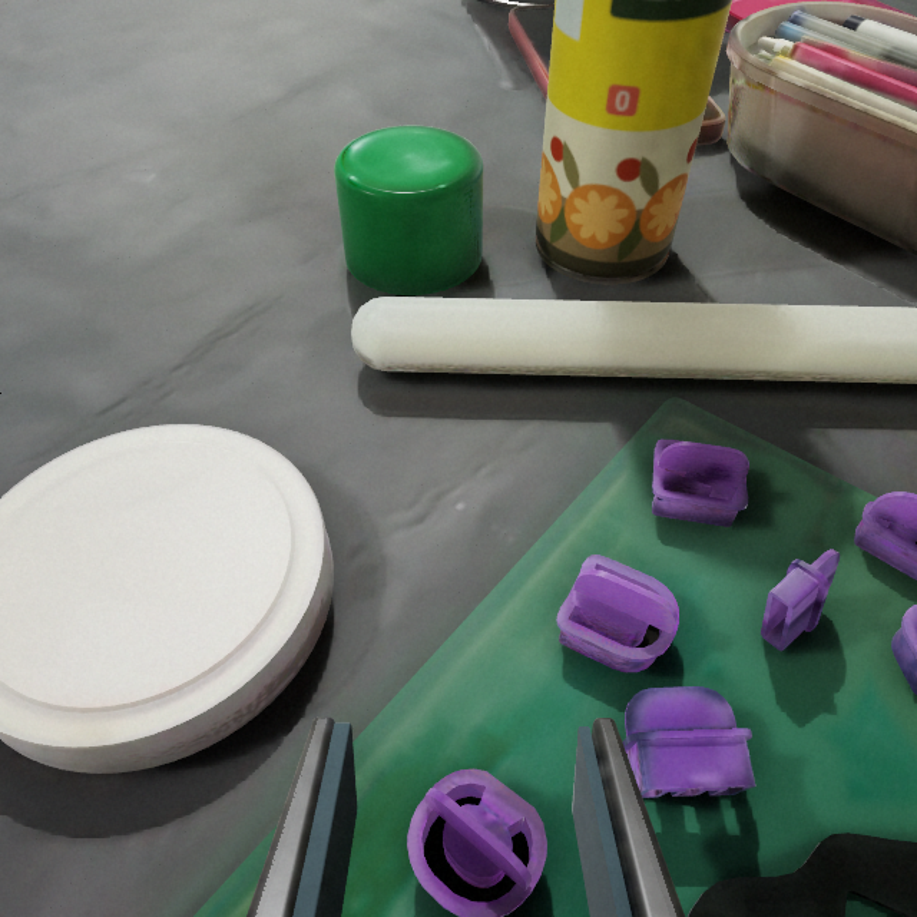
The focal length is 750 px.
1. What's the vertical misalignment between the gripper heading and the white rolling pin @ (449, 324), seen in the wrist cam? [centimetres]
Up 5.1 cm
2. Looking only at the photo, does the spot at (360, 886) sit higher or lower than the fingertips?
Lower
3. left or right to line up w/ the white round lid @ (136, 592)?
Left
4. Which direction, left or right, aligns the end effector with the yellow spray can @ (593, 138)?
Right
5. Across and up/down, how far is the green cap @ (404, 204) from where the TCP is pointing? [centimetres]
Left 2.1 cm, up 8.7 cm
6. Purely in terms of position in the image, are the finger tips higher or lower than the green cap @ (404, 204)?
Lower
